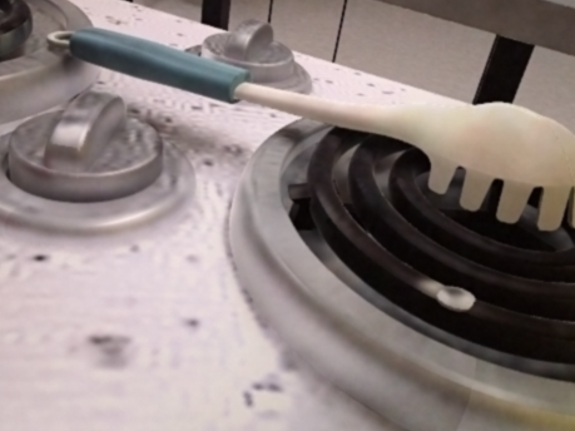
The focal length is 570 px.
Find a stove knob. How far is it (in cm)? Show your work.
Position in the image: (78, 153)
Opposite edges: (61, 110), (106, 200)
Apparent size = √((106 - 61)² + (200 - 110)²) = 101 px
True size ≈ 2.3 cm
Distance from the camera = focal length · true size / apparent size = 570 · 2.3 / 101 = 13.0 cm
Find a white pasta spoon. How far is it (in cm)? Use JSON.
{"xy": [520, 162], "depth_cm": 12.9}
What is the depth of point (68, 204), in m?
0.129
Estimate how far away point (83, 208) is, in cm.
12.9
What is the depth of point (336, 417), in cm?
10.2
